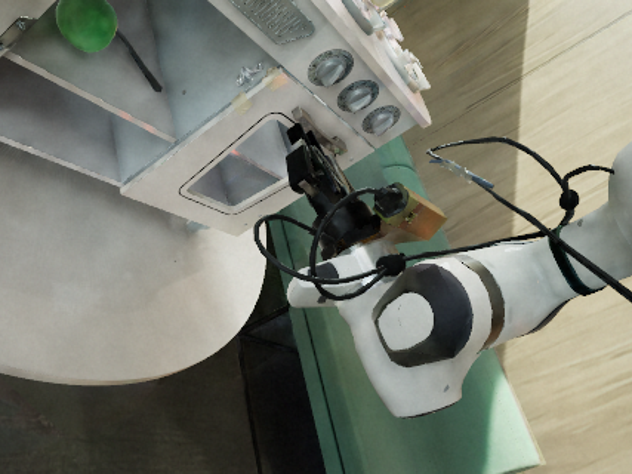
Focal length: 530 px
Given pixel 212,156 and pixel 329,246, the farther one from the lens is pixel 212,156.
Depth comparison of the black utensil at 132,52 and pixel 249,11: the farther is the black utensil at 132,52.
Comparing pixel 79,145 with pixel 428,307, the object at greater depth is pixel 79,145.
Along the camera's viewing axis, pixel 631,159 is 32.2 cm out.
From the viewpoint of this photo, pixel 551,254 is 48.9 cm away.
